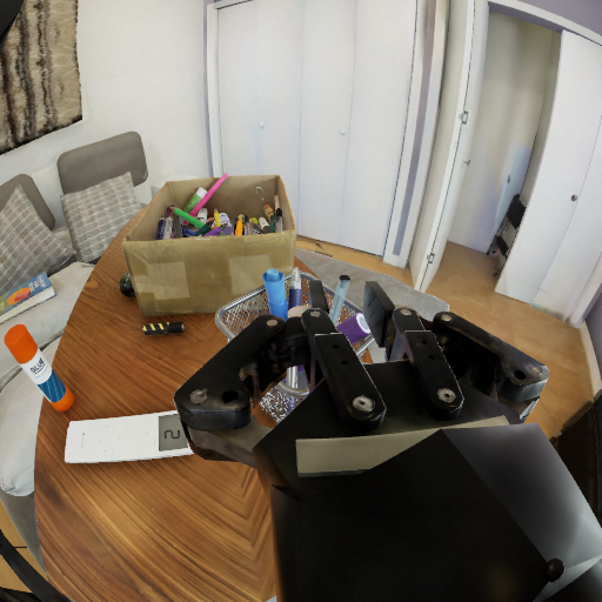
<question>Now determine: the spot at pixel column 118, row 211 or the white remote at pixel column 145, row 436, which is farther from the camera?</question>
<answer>spot at pixel column 118, row 211</answer>
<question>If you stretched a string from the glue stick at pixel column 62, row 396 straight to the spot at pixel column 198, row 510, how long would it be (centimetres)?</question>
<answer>18.0</answer>
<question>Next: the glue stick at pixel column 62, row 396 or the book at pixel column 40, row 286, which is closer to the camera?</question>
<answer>glue stick</answer>
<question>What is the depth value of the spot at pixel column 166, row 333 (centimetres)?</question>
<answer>33.1</answer>
